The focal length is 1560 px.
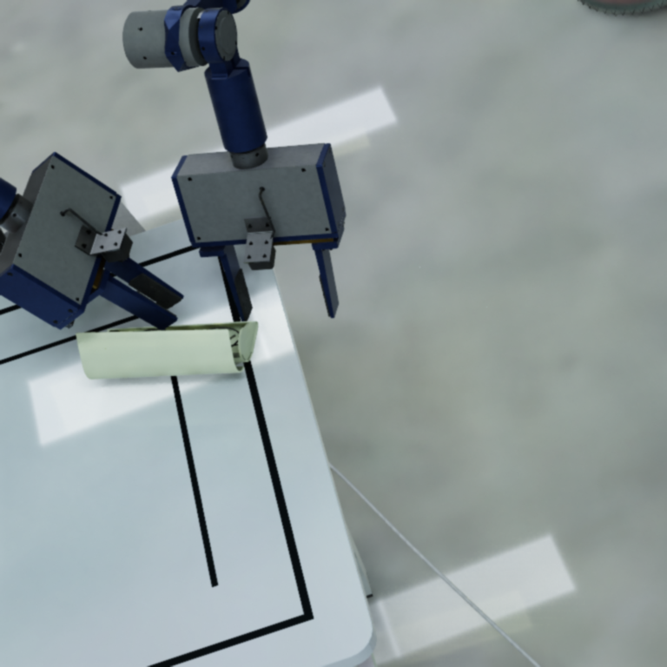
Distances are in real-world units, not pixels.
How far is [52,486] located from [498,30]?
1.776 meters

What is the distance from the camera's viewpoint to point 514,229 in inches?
106.50

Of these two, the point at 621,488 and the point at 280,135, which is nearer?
the point at 621,488

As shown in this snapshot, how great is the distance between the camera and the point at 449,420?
2475mm

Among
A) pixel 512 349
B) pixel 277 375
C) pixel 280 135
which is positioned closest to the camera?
pixel 277 375

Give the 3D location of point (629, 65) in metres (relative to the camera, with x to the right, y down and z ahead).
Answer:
(0.550, -0.498, 2.900)

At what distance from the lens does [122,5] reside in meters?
3.416

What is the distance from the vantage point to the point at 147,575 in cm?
146.3

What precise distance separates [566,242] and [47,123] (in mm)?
1167

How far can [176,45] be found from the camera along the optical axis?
143.3 centimetres

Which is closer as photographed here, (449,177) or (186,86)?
(449,177)

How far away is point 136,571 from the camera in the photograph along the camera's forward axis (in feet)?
4.817

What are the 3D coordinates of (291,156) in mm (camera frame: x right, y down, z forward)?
(-41, -171, 1509)

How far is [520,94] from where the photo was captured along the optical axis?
292.2 cm

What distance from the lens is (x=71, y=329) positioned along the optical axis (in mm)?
1696

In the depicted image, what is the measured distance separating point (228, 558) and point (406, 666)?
832mm

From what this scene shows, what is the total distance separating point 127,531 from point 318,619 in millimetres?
226

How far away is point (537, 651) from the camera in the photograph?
218.1 centimetres

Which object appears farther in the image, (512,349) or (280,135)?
(280,135)

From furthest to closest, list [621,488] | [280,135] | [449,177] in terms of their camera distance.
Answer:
1. [280,135]
2. [449,177]
3. [621,488]

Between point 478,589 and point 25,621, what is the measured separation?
952 mm

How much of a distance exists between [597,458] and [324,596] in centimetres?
104.5

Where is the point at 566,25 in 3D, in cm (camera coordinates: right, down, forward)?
(45.1, -59.5, 301.5)
